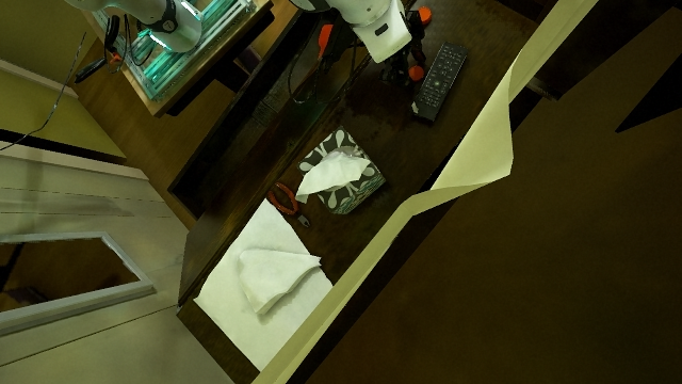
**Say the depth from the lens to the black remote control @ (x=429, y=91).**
24.6 in

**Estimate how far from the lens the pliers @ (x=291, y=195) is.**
27.4 in

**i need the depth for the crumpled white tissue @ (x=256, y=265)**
27.1 in

